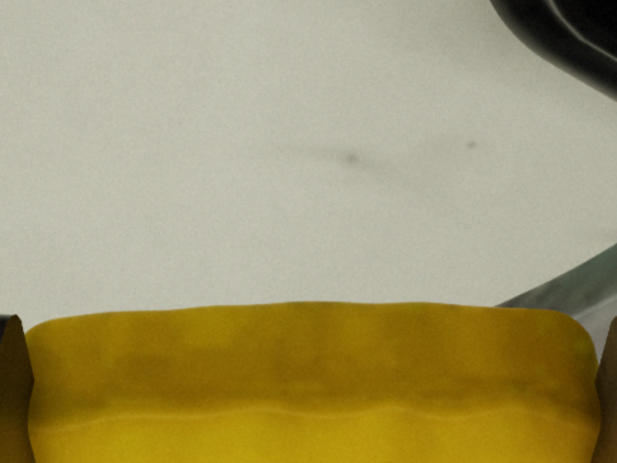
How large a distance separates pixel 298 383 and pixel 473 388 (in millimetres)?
15

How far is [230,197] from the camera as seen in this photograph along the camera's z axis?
0.237 meters

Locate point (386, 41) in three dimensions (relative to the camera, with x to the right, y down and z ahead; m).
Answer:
(0.015, -0.038, 0.208)

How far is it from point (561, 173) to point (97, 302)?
114 mm

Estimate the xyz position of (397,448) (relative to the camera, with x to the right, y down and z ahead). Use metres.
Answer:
(0.008, 0.019, 0.096)

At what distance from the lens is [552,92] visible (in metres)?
0.217

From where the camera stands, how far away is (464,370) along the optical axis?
9.4cm

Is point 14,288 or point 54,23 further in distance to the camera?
point 14,288

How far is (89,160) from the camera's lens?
0.229 m

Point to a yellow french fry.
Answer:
(249, 406)

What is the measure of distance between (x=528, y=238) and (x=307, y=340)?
159 mm

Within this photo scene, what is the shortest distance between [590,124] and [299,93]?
6.2 centimetres

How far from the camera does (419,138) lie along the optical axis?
22.5cm

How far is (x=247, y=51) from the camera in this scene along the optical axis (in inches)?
8.25

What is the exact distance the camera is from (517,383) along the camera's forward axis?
0.092m

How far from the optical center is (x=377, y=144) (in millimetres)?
227
